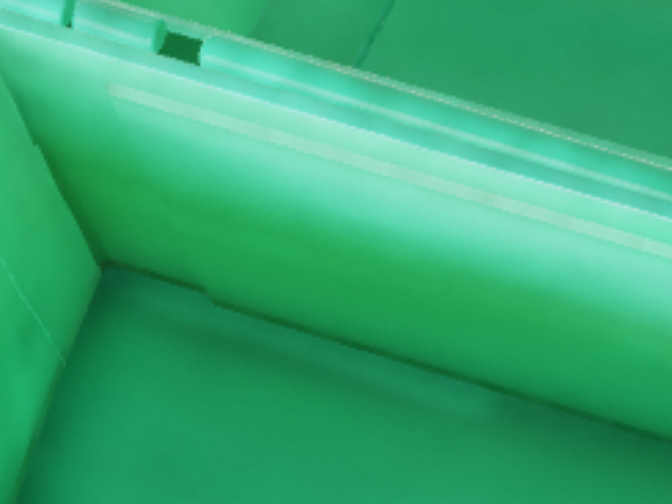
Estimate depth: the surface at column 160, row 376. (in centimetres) Maybe 40.6 centimetres.
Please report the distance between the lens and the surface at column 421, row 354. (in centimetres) Close to 39.9 centimetres.
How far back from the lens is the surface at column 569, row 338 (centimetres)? Looks like 37.8 centimetres.
